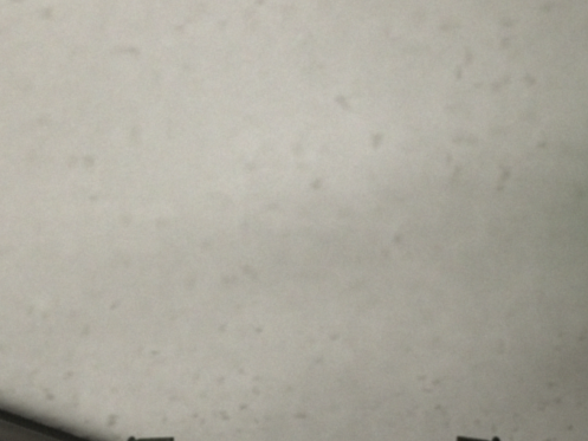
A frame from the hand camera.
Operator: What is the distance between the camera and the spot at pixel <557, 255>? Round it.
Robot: approx. 27 cm
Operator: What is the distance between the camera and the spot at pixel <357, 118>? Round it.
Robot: approx. 25 cm
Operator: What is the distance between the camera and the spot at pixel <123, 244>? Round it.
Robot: approx. 26 cm
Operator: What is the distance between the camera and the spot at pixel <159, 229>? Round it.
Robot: approx. 26 cm
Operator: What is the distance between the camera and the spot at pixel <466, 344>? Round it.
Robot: approx. 27 cm
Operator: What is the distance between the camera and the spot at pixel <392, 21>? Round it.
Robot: approx. 25 cm
